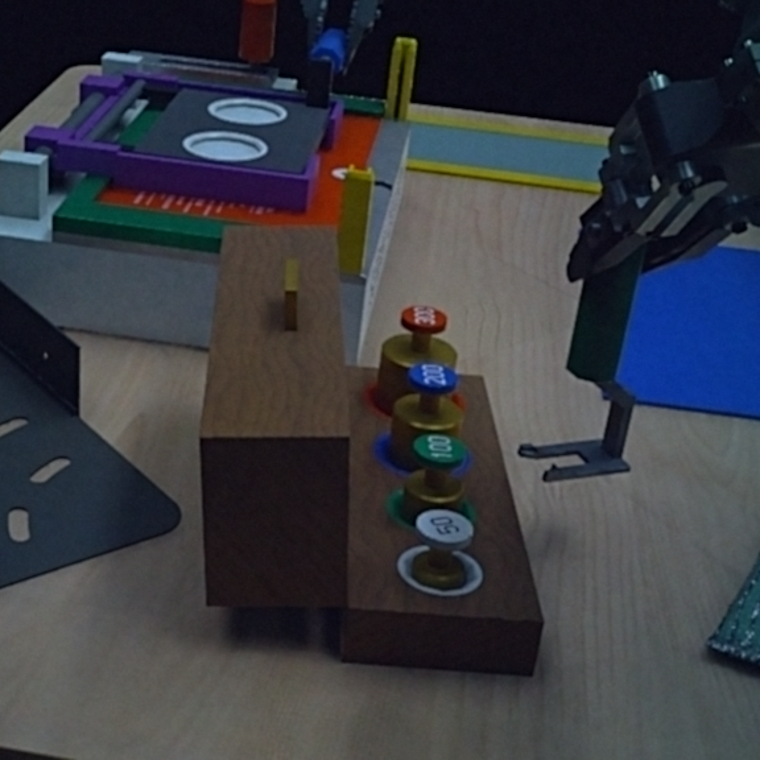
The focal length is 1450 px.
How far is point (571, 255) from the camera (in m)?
0.562
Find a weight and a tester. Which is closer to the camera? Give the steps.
Weight: pixel (436, 573), depth: about 54.5 cm
Tester: pixel (217, 128), depth: about 83.7 cm
Compare the depths: 54.5 < 83.7
Answer: weight
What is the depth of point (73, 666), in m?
0.527
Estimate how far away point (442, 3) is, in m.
1.975
